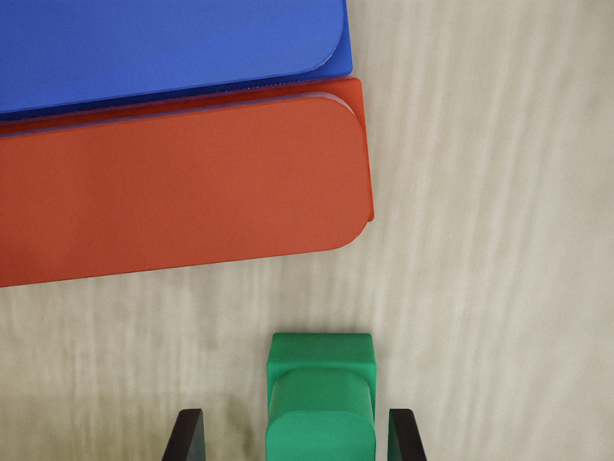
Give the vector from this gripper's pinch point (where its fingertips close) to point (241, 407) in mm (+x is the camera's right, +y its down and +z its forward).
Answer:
(-19, 1, 26)

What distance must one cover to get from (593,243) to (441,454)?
0.280 ft

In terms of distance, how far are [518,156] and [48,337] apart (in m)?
0.16

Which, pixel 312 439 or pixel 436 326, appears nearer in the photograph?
pixel 312 439

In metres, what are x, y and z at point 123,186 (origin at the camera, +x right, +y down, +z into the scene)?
(-0.033, -0.008, 0.098)

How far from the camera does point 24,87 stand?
0.09 meters

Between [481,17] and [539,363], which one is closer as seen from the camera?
[481,17]

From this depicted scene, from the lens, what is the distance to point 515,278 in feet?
0.54

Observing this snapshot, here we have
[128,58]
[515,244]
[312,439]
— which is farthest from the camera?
[515,244]

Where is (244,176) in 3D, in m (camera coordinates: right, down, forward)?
(-0.011, -0.010, 0.096)

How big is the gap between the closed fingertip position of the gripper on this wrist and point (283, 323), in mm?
33

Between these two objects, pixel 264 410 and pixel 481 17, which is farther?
pixel 264 410

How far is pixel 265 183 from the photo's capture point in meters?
0.10

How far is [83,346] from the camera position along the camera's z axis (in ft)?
0.57

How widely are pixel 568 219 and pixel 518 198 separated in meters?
0.02

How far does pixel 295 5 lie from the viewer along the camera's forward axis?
8.8cm

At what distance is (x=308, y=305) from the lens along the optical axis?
0.551 feet

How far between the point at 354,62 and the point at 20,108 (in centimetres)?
8.5

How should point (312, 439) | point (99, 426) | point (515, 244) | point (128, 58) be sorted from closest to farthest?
1. point (128, 58)
2. point (312, 439)
3. point (515, 244)
4. point (99, 426)

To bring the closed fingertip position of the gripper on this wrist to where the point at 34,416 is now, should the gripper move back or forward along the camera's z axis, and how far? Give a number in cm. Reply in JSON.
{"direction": "forward", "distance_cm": 2.9}

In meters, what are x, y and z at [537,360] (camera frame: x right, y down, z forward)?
(0.073, 0.041, 0.171)

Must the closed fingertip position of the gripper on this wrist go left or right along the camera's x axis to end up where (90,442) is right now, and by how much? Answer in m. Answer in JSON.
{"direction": "left", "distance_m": 0.072}

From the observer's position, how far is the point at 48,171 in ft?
0.32

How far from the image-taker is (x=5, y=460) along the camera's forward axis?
0.19 meters

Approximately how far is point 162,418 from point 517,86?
15.2 cm

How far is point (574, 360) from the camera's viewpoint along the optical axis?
0.17 metres
